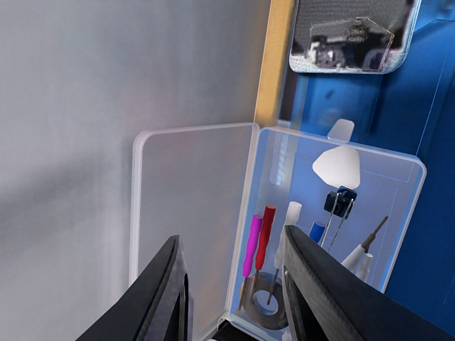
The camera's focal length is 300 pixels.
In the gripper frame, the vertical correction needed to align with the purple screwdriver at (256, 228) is 8.8 centimeters down.
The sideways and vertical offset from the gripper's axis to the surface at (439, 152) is 13.2 centimeters right and 1.2 centimeters down.
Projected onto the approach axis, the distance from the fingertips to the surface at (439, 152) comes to 8.2 centimeters.
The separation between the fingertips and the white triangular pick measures 13.0 centimeters.
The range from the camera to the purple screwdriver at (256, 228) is 23.2 centimeters.
